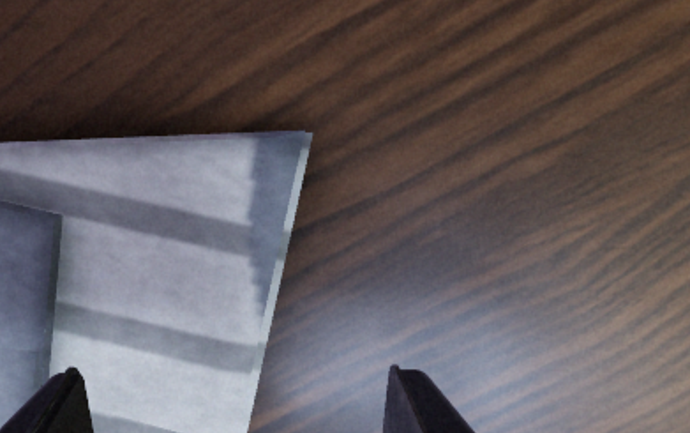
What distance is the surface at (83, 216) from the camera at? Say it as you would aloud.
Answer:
one hundred sixty-nine millimetres
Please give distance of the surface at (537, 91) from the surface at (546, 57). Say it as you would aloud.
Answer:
seven millimetres
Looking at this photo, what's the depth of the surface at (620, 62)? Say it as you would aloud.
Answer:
one hundred seventy-five millimetres
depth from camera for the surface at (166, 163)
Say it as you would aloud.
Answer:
one hundred sixty-eight millimetres
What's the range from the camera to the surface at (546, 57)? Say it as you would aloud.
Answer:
one hundred seventy-four millimetres
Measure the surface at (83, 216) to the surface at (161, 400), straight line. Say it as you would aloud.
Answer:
forty-five millimetres
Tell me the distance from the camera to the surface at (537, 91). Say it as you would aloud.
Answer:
one hundred seventy-five millimetres
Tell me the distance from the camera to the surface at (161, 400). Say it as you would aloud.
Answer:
one hundred seventy-four millimetres
